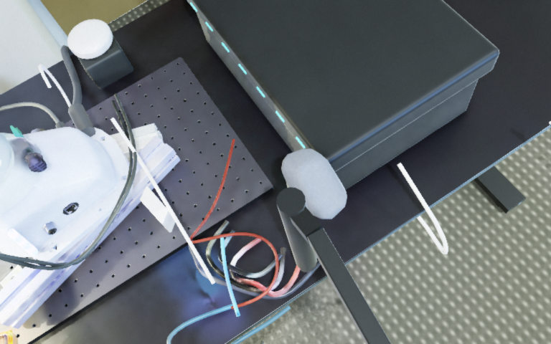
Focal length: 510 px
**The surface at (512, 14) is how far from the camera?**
86.5 centimeters

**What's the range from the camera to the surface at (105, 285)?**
73.9 centimeters

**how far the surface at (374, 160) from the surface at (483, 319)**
84.4 centimeters

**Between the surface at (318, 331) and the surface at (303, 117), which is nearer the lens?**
The surface at (303, 117)

